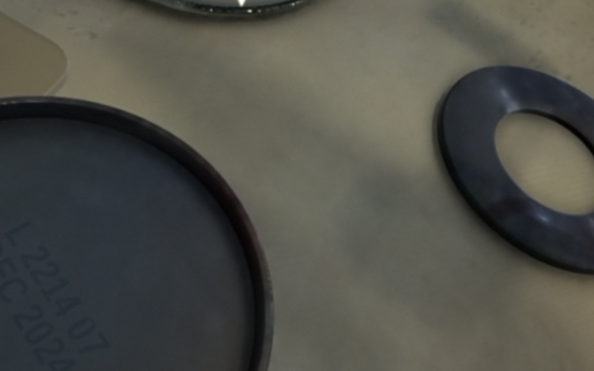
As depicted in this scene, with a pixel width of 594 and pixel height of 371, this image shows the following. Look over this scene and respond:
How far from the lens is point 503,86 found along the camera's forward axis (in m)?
0.313

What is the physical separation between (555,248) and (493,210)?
0.100 feet

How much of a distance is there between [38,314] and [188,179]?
0.037 m

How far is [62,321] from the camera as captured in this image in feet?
0.291

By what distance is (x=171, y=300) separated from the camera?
9.6cm

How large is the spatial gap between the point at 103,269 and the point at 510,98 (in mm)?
262

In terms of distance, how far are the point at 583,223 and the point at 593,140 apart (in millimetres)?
55

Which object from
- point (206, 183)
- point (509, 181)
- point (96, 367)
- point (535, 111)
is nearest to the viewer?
point (96, 367)

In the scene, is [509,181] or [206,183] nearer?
[206,183]

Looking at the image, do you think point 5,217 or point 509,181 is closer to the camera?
point 5,217

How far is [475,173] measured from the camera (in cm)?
27.5

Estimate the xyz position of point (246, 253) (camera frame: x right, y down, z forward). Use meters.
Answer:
(-0.009, 0.012, 0.104)

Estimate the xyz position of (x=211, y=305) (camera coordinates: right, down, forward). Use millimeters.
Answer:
(-15, 20, 98)

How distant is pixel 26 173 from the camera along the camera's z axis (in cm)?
9.9

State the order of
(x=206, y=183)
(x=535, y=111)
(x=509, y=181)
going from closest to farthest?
1. (x=206, y=183)
2. (x=509, y=181)
3. (x=535, y=111)

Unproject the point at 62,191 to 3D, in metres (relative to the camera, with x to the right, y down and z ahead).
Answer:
(-0.042, 0.001, 0.100)

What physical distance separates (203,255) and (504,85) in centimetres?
25.2

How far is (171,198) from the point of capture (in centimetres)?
10.6

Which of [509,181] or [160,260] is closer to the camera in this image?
[160,260]

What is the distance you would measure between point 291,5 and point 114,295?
0.229 meters

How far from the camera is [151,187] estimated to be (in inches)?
4.16

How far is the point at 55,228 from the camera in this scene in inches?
3.78

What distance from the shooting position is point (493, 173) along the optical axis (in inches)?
10.97
